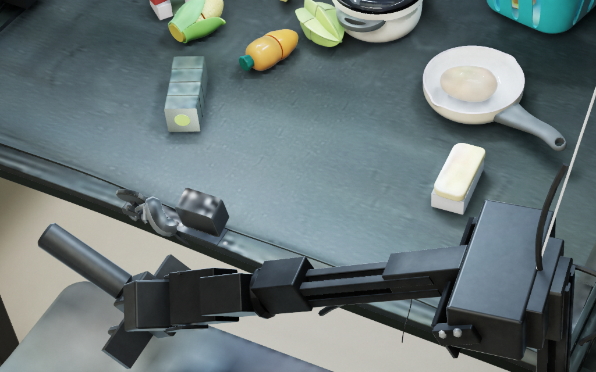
The distance from the camera to the spot at pixel (549, 246) comes out to 0.8 m.
The distance from the camera to the segmented block @ (185, 110) comes out to 1.4 m.
The distance from the camera to the white round container @ (380, 24) comes out to 1.5 m.
The distance from the camera to the spot at pixel (230, 85) comes out to 1.5 m.
The distance from the camera to the light green toy @ (325, 22) comes out to 1.5 m.
The distance from the camera to the toy egg @ (472, 81) comes out to 1.4 m.
Relative to the camera, the yellow white block @ (454, 178) sits at a depth of 1.3 m.
